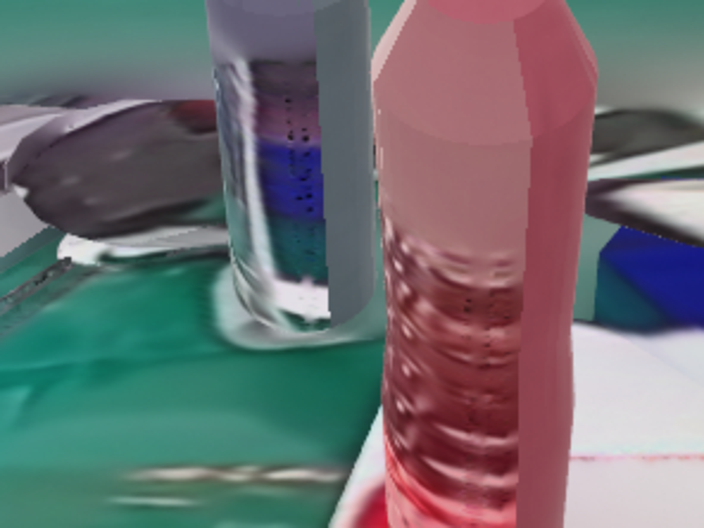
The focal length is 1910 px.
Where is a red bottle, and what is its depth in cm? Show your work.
Position in the image: (450, 136)
Opposite edges: (382, 264), (577, 264)
Size in pixels = 577 − 382 = 195 px
Real size ≈ 6.5 cm
Distance from the camera = focal length × real size ÷ size in pixels = 1910 × 6.5 ÷ 195 = 63.7 cm
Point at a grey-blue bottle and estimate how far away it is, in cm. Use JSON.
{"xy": [272, 67], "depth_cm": 75.1}
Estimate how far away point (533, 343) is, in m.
0.655
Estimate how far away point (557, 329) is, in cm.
66.0
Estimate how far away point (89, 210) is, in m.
0.886
